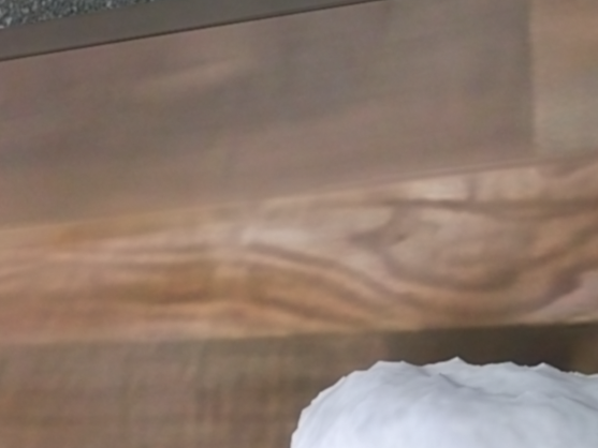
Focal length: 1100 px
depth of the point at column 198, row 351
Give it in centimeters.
31.7
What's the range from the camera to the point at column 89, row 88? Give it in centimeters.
35.2
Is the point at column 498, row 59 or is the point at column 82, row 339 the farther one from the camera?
point at column 82, row 339
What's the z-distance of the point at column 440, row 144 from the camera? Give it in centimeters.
28.7
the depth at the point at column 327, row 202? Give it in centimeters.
30.2
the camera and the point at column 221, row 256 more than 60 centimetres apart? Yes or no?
No.
